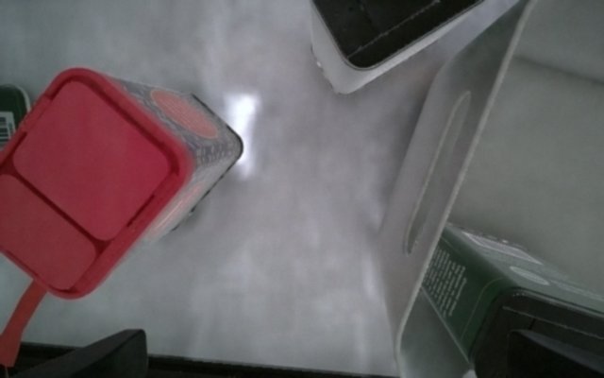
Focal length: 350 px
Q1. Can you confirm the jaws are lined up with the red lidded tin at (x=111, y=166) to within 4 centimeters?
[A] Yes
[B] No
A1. [B]

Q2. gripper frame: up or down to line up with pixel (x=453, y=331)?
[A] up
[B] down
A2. [B]

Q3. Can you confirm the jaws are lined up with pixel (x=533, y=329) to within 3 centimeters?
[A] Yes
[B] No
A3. [B]

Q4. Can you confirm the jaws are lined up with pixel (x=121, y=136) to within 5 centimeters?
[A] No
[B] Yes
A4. [A]

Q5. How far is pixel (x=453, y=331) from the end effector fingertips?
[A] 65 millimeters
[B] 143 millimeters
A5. [A]

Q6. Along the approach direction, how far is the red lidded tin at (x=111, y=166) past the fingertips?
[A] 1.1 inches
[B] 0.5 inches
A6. [A]

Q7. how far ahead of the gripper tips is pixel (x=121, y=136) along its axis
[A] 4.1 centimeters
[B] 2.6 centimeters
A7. [B]

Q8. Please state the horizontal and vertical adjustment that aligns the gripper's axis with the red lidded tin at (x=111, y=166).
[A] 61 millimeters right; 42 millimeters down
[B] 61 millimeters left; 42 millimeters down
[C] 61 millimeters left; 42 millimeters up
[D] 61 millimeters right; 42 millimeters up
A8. [C]

